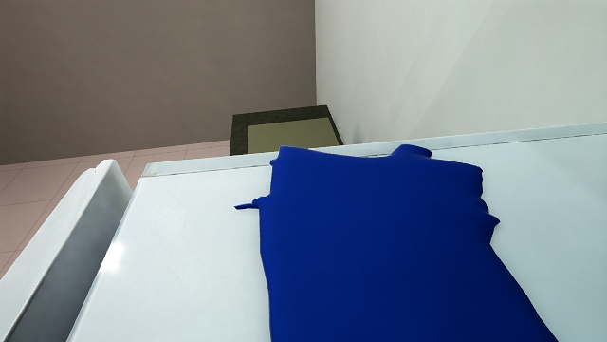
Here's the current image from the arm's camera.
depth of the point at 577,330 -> 144 mm
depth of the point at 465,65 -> 720 mm
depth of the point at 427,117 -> 928 mm
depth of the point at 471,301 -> 146 mm
